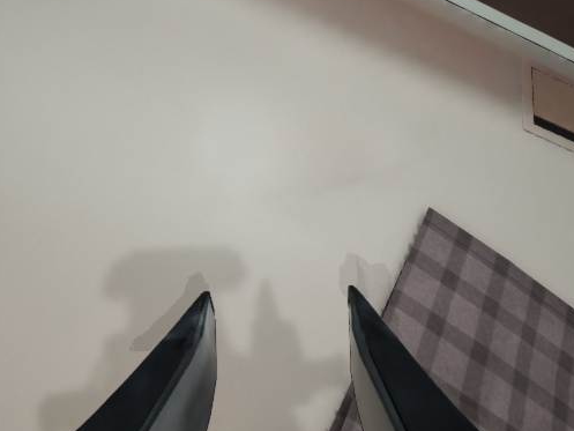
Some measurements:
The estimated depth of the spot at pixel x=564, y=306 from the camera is 318 millimetres.
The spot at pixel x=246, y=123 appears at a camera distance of 303 millimetres.
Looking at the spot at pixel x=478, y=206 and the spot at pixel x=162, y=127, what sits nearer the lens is the spot at pixel x=162, y=127.
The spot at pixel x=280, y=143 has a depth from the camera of 305 millimetres.
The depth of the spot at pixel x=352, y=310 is 97 millimetres.
